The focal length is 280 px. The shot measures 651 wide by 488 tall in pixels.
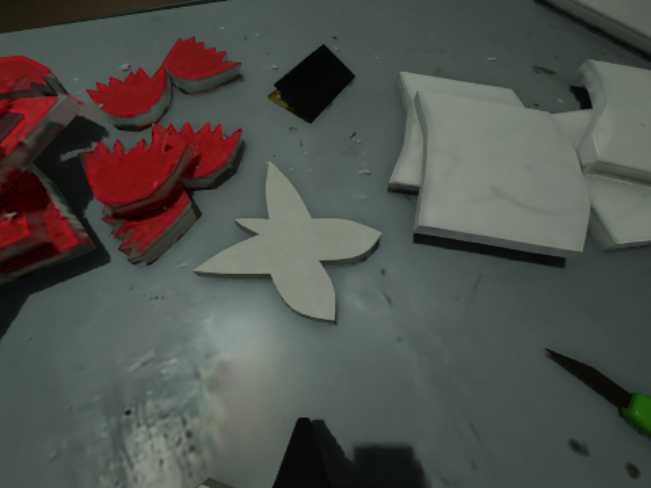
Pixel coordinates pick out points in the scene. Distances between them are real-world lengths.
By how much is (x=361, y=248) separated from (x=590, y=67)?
0.777ft

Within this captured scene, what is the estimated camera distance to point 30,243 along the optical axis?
130 millimetres

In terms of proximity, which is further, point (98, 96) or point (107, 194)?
point (98, 96)

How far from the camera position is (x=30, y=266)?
136mm

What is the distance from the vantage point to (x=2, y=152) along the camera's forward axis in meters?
0.131

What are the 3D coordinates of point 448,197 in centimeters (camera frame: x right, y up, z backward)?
(7.1, 2.7, -16.8)

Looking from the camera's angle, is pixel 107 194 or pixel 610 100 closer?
pixel 107 194

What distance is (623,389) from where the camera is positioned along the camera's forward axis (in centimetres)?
14.5

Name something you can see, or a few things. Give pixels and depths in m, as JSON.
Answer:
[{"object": "folded black card", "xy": [320, 77], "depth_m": 0.230}]

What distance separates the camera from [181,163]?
0.551 feet

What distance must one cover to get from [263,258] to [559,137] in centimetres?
20.6

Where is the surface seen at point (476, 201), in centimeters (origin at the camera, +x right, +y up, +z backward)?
(8.7, 2.5, -16.8)

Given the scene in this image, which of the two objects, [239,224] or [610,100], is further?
[610,100]

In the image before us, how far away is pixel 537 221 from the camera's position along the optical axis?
0.165 meters

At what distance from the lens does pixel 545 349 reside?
150mm

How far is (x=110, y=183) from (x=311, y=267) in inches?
4.98

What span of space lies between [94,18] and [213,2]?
11.9 centimetres

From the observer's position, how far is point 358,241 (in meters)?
0.165
